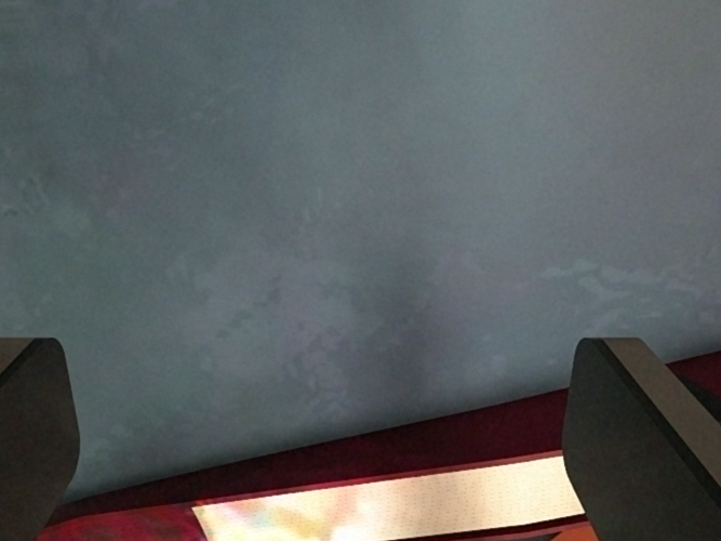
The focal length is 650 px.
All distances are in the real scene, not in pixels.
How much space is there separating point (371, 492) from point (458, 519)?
29 mm

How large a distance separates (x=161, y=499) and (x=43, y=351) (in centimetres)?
15.0

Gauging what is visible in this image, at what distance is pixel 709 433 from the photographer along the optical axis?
6.6cm

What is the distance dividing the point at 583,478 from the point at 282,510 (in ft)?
0.46

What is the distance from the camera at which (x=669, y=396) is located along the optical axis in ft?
0.24

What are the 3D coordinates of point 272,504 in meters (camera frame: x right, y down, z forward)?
(-0.028, 0.075, 0.207)

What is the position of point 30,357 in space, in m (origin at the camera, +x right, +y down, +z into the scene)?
(-0.040, 0.011, 0.079)

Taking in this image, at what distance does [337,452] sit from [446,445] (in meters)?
0.04

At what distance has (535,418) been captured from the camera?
0.21 m

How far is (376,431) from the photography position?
8.70 inches

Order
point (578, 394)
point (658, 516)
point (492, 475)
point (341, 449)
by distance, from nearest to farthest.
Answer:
1. point (658, 516)
2. point (578, 394)
3. point (492, 475)
4. point (341, 449)

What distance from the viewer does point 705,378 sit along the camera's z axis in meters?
0.20

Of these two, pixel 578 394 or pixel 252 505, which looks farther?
pixel 252 505

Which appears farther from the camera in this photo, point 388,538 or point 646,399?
point 388,538

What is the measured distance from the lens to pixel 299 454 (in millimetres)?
219

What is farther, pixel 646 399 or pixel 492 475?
pixel 492 475

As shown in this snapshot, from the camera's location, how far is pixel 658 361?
8.0cm

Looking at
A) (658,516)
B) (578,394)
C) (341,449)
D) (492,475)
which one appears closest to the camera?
(658,516)

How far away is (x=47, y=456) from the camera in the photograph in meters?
0.08

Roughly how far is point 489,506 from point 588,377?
0.425 feet

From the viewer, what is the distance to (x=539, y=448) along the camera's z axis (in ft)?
0.64

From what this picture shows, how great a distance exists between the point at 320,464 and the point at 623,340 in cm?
14.5

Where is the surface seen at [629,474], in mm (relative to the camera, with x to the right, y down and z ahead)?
(30, 23, 73)
